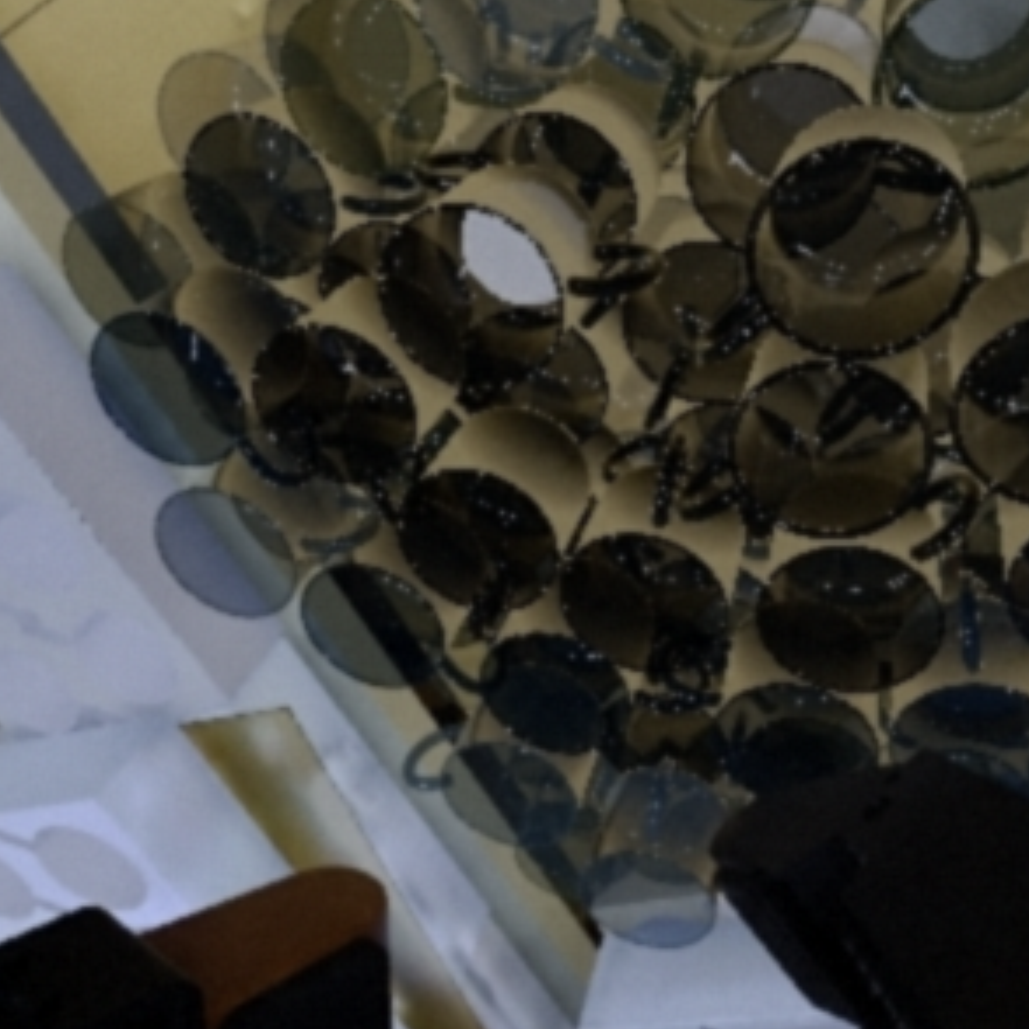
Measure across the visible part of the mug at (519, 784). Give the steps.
Physical span ≈ 7.1 cm
Opposite edges: (424, 738), (576, 812)
Apparent span = √((576 - 424)² + (812 - 738)²) = 169 px
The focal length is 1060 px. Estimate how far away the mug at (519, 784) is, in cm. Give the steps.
Distance = focal length · physical span / apparent span = 1060 · 7.1 / 169 = 44.5 cm
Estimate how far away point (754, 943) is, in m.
0.522
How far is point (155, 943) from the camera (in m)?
0.121
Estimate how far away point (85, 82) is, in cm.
45.4
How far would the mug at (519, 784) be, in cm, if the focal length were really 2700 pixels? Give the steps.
Distance = focal length · physical span / apparent span = 2700 · 7.1 / 169 = 113.4 cm
